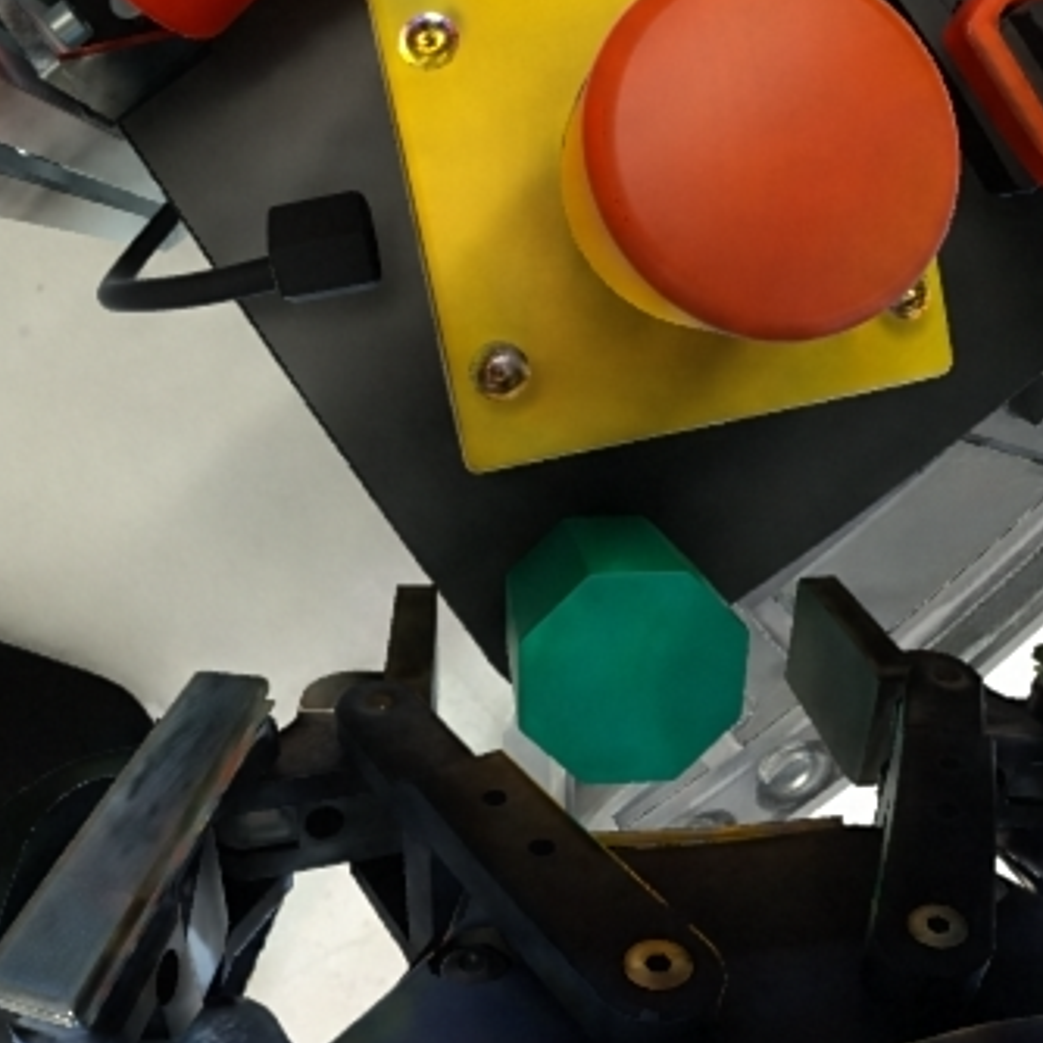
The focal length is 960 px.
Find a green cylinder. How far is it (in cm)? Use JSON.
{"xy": [585, 610], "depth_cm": 14.7}
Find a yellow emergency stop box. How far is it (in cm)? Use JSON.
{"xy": [647, 126], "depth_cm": 7.8}
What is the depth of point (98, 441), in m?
0.907
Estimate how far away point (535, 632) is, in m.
0.148
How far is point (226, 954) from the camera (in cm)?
10.4
